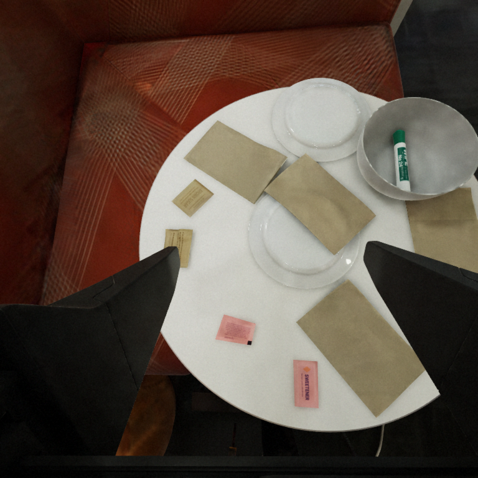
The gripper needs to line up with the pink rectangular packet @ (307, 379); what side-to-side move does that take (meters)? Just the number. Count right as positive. 0.085
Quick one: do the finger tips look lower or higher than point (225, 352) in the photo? higher
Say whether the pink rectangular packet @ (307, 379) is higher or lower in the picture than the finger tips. lower
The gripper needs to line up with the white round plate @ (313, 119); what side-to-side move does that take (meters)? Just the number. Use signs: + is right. 0.118
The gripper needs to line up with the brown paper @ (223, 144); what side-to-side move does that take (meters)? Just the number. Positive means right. -0.052
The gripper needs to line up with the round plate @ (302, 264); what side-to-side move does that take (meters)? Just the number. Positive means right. 0.084
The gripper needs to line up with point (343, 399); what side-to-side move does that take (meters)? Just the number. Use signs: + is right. 0.137
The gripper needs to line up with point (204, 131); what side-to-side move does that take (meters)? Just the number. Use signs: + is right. -0.091
